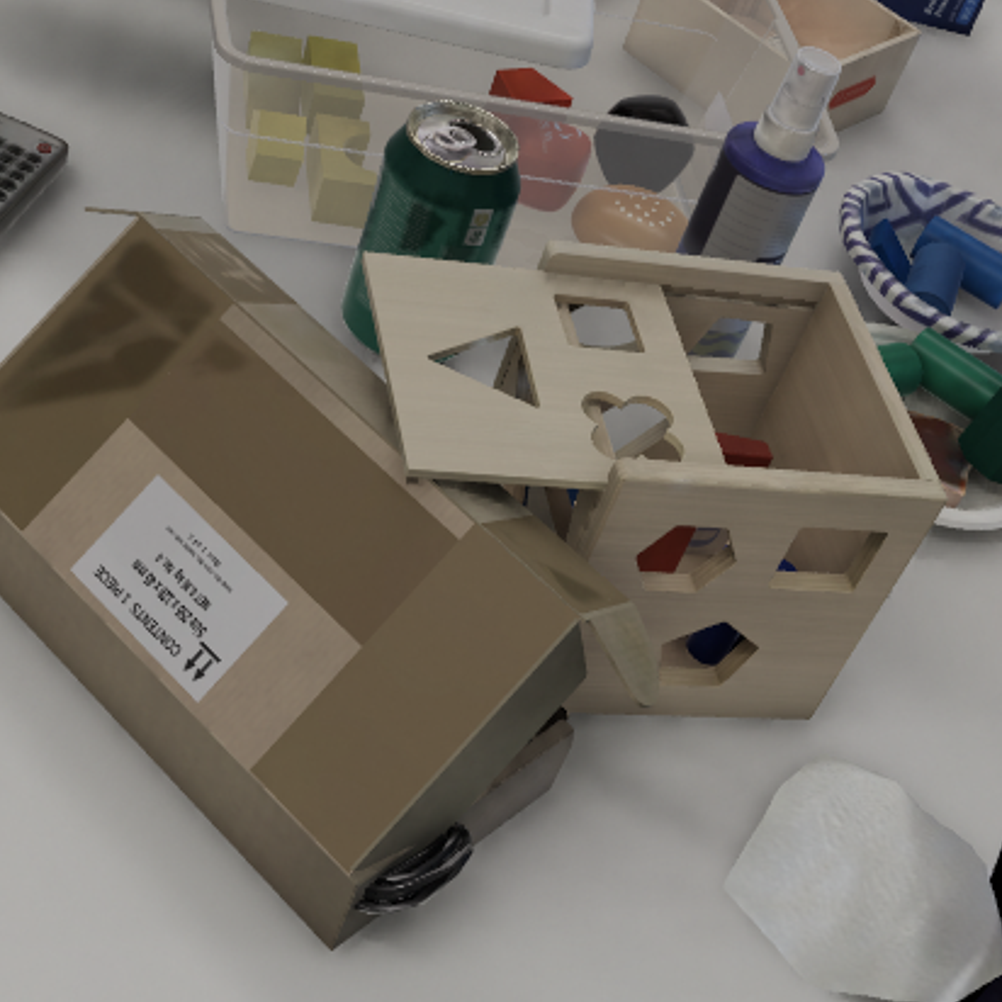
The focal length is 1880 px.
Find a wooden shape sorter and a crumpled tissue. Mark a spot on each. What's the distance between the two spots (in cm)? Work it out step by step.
Wooden shape sorter: pixel (857, 509), depth: about 73.2 cm
Crumpled tissue: pixel (893, 910), depth: about 75.4 cm
Difference across the image: about 16.3 cm
Depth difference = 75.4 - 73.2 = 2.2 cm
Total distance = sqrt(difference across the image^2 + depth difference^2) = sqrt(16.3^2 + 2.2^2) = 16.4 cm
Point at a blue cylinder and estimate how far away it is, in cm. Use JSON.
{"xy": [988, 285], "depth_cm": 109.5}
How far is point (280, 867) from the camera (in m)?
0.68
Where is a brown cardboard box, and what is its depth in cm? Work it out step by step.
Pixel: (387, 655)
Opposite edges: (47, 311), (516, 814)
Span in the image = sqrt((516 - 47)^2 + (814 - 311)^2) = 688 px
True span: about 27.0 cm
Depth = focal length * true span / span in the image = 1880 * 27.0 / 688 = 73.8 cm
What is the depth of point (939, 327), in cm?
102.3
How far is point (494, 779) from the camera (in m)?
0.70
